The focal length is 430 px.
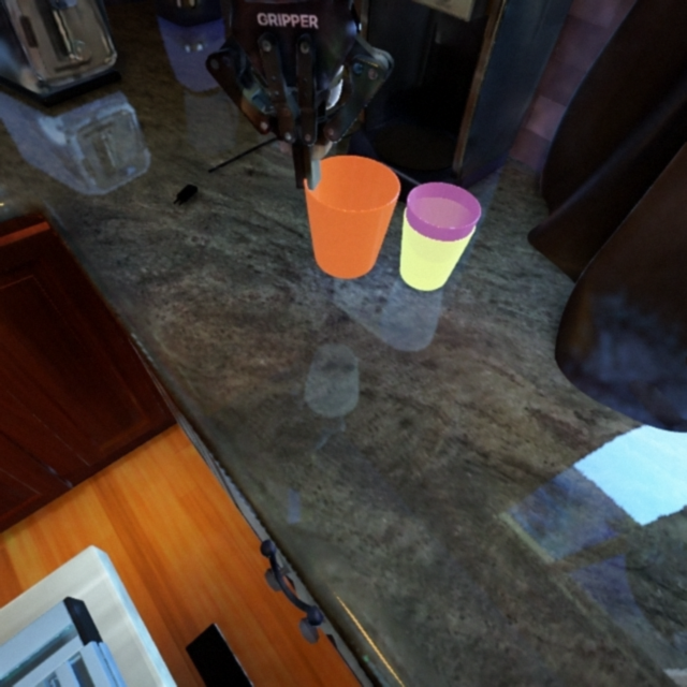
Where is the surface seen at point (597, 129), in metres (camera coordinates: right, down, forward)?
(0.313, -0.264, 0.528)

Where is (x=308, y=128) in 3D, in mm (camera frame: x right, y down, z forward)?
(-25, -153, 305)

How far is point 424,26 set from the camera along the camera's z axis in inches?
24.33

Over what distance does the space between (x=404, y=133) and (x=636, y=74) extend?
0.989 ft

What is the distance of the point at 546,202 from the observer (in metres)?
0.635

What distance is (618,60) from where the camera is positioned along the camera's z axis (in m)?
0.477

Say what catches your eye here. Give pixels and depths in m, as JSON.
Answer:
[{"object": "orange cup", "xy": [350, 219], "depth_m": 0.325}]

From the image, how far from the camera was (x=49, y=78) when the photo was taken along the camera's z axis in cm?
66.5

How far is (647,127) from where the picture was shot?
1.521 ft

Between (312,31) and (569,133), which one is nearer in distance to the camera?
(312,31)

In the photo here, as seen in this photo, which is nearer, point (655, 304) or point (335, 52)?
point (335, 52)

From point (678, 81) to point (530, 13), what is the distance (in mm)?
170

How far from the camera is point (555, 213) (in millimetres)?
586

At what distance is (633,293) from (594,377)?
0.100 meters

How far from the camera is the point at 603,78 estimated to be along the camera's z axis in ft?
1.623

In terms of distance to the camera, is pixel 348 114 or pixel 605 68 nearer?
pixel 348 114

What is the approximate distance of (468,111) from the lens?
0.517 m

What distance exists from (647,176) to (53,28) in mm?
830
